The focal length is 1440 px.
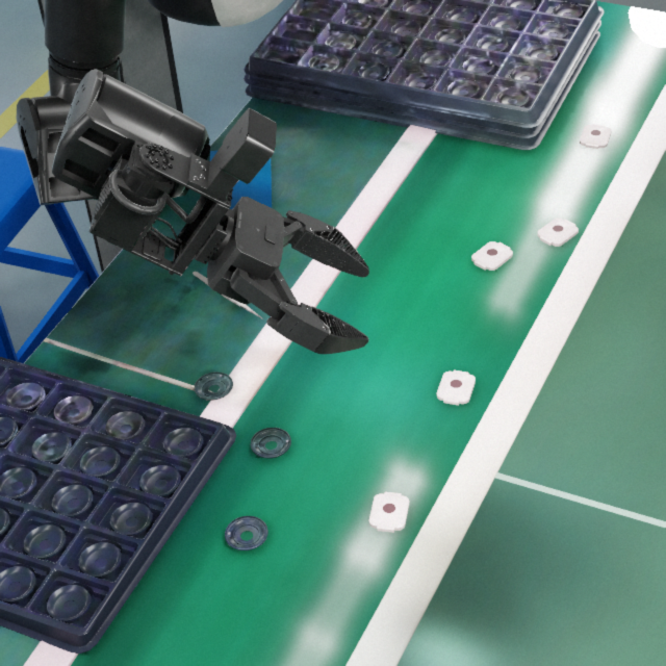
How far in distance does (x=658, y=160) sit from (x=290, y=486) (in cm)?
71.8

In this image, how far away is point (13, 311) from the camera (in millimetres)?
2886

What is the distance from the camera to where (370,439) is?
1591 millimetres

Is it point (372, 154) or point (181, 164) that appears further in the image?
point (372, 154)

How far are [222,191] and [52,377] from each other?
51.0 cm

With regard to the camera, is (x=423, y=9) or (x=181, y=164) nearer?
(x=181, y=164)

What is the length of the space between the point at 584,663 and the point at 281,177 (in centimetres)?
84.5

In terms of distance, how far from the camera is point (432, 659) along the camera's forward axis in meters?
1.375

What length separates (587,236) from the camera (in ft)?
5.941

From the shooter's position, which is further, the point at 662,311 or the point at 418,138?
the point at 418,138

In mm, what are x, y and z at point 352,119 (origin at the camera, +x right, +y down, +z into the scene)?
(27, -302, 2038)

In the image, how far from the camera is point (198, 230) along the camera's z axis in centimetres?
127.6

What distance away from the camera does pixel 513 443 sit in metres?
1.568

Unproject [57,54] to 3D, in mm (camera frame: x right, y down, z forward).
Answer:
(-290, -294, 1521)

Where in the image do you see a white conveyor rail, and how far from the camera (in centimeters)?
(365,205), 188.9 centimeters

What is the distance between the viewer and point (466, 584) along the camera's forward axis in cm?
143.6

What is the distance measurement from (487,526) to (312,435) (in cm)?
23.1

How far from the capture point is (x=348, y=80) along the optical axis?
201.3 cm
